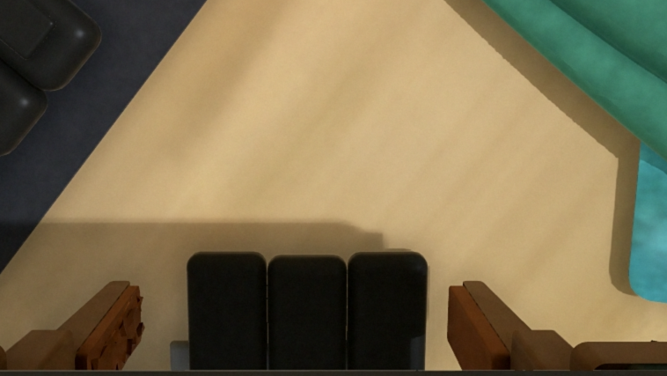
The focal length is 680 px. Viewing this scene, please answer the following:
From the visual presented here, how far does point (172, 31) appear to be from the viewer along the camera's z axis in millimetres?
146

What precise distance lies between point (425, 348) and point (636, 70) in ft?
0.244

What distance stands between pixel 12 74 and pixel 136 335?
0.059 m

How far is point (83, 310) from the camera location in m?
0.127

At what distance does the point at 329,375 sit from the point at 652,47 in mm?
101

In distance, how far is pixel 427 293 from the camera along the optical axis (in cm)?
15.5

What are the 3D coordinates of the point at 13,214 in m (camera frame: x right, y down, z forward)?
(-0.072, 0.006, 0.153)

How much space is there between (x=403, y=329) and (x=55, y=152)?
0.286ft

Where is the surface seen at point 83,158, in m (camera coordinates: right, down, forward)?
(-0.056, -0.007, 0.151)

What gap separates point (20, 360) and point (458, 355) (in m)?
0.080

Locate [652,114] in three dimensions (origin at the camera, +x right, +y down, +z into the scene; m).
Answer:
(0.064, -0.015, 0.140)

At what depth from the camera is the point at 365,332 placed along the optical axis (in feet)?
0.507

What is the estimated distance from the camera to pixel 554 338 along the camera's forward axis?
0.108 m

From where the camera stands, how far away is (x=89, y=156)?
0.153 m

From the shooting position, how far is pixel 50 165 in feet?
0.495

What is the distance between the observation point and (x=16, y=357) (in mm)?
98

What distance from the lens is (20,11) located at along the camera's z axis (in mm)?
130

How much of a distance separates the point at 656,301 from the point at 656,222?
0.020 m
